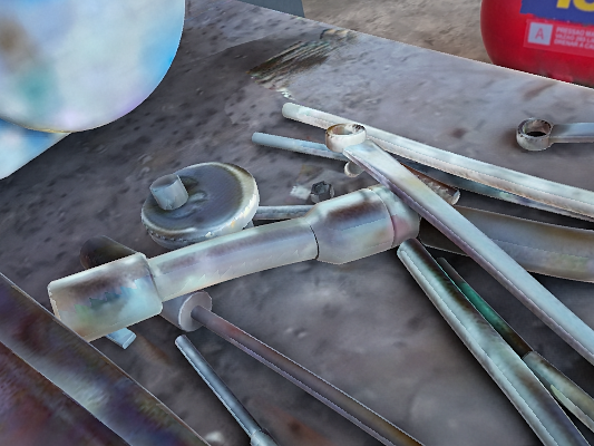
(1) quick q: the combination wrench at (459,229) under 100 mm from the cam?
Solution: No
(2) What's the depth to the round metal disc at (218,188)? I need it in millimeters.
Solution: 266 mm
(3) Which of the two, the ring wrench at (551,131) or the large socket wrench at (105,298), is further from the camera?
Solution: The ring wrench
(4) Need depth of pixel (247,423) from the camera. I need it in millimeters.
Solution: 220 mm
